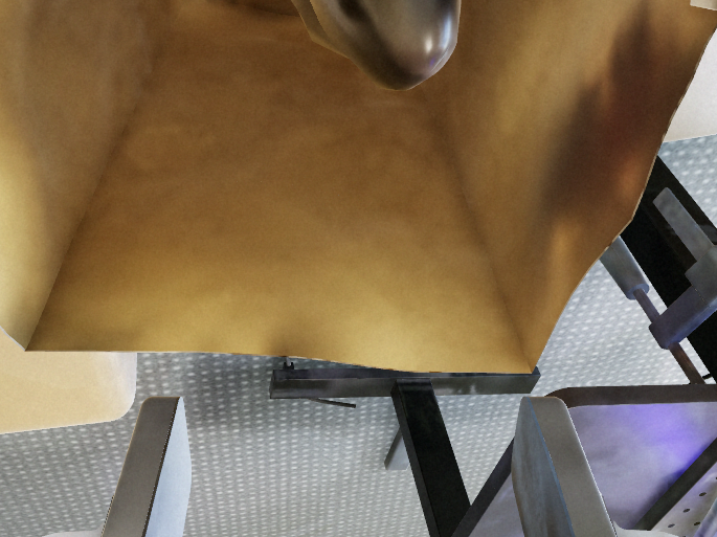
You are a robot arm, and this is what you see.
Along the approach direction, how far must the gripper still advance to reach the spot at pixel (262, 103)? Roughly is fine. About 27 centimeters.
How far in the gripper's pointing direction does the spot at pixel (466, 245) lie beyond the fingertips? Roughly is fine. About 17 centimeters.
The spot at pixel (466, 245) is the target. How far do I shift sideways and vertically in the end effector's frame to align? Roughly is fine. Right 6 centimeters, then down 6 centimeters.
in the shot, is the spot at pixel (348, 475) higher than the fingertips No.
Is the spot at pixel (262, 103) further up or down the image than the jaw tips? Up.
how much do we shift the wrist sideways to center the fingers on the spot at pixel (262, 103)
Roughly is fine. Left 4 centimeters.
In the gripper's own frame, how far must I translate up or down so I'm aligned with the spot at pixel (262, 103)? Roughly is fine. Down 3 centimeters.
